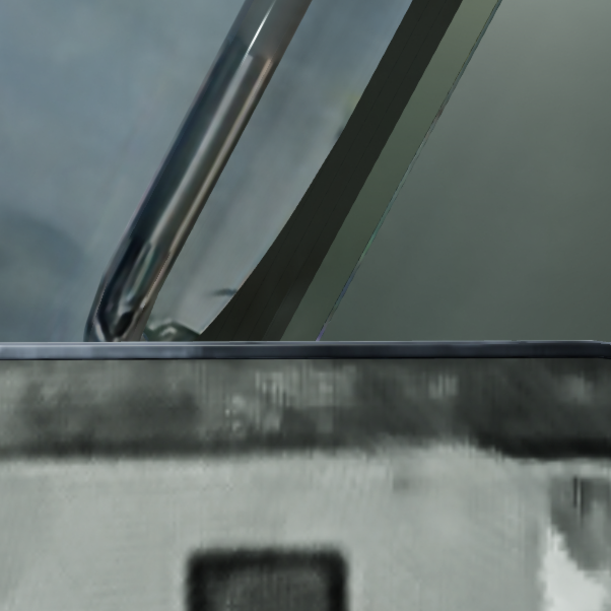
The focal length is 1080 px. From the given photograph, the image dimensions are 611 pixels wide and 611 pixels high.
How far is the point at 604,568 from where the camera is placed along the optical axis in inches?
3.94

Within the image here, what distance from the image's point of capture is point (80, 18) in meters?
0.633

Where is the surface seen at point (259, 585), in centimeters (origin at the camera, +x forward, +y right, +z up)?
(9.9, -0.4, -2.6)

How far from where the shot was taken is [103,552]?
9.8cm

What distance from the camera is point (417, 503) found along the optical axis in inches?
3.92

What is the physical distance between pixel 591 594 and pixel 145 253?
48.2 cm

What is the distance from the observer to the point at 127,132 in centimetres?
63.6

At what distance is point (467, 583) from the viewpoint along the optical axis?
0.100 meters

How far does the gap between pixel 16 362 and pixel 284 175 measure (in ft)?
1.790

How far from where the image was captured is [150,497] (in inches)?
3.88

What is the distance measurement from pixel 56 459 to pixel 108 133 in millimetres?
558

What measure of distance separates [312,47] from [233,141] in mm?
99

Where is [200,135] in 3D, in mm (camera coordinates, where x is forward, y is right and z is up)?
(563, -55, 88)

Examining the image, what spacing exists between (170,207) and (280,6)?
0.118m

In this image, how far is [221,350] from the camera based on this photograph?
3.88 inches

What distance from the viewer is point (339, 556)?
9.9cm

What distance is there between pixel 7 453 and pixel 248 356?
2.4 centimetres

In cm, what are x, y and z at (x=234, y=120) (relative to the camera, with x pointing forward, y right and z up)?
(56.6, -3.7, 9.7)
